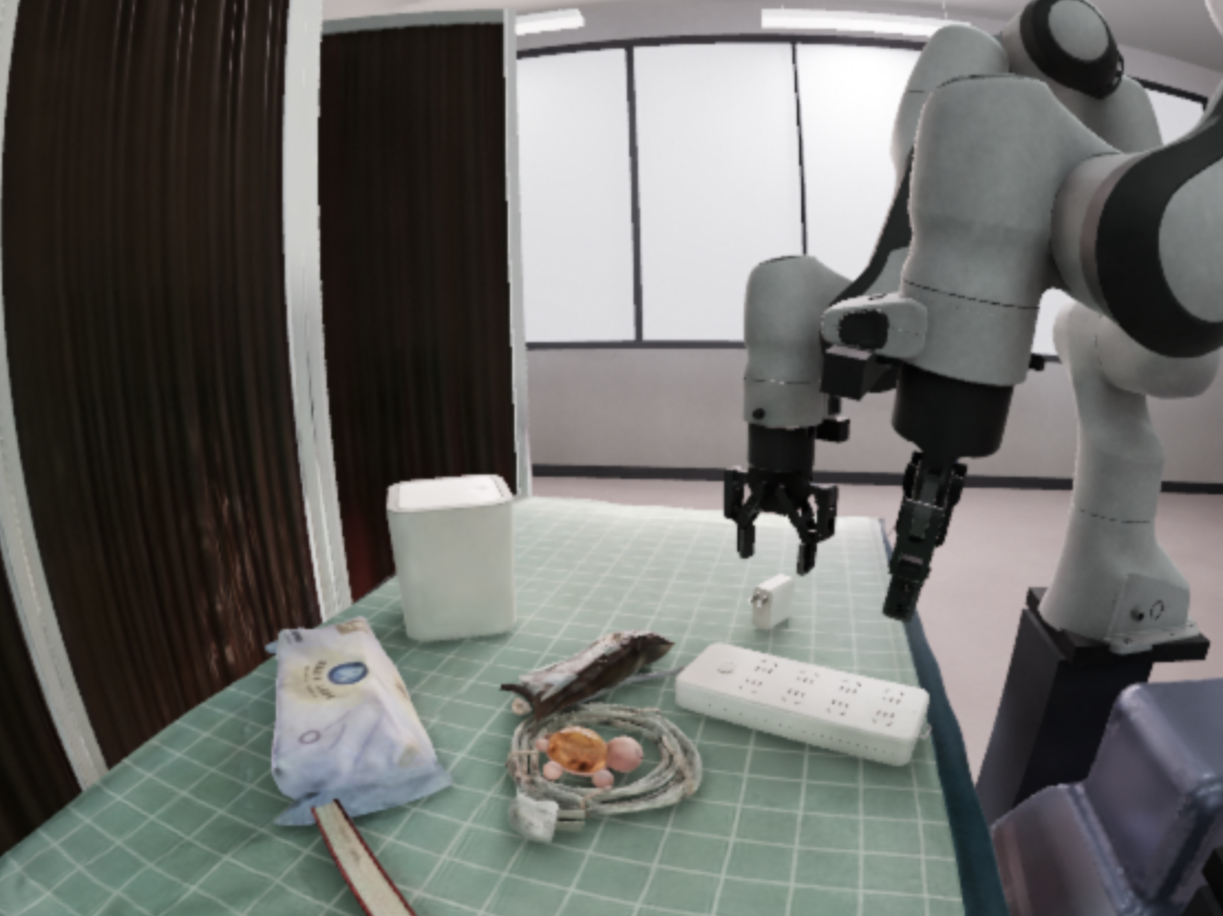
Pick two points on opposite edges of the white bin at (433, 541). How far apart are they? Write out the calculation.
Physical size: about 13.2 cm
Edges: (395, 564), (514, 550)
Apparent size = sqrt((514 - 395)^2 + (564 - 550)^2) = 120 px
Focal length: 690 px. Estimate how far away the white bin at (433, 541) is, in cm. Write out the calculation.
Distance from the camera = focal length * physical size / apparent size = 690 * 13.2 / 120 = 75.9 cm
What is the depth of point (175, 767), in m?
0.503
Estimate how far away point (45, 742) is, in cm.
46.1
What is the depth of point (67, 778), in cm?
47.9
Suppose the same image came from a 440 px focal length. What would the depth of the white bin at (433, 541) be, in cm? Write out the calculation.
Distance from the camera = focal length * physical size / apparent size = 440 * 13.2 / 120 = 48.4 cm
